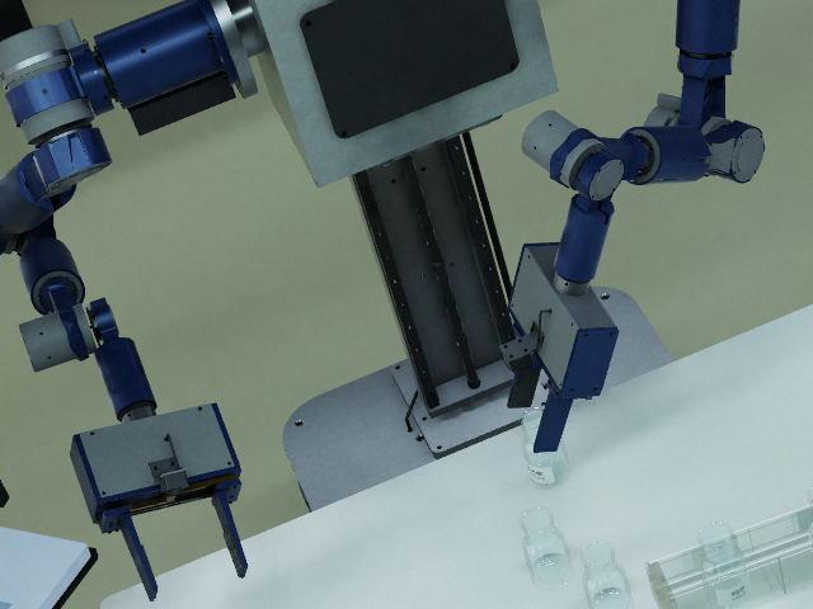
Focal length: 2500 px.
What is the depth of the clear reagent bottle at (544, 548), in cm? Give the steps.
Actual size ≈ 4.4 cm
Opposite edges: (524, 554), (566, 543)
Apparent size = √((566 − 524)² + (554 − 543)²) = 43 px
Distance = focal length × actual size / apparent size = 2500 × 4.4 / 43 = 255.8 cm
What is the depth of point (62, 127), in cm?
255.4
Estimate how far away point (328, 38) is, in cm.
253.2
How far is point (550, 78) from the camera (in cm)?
265.8
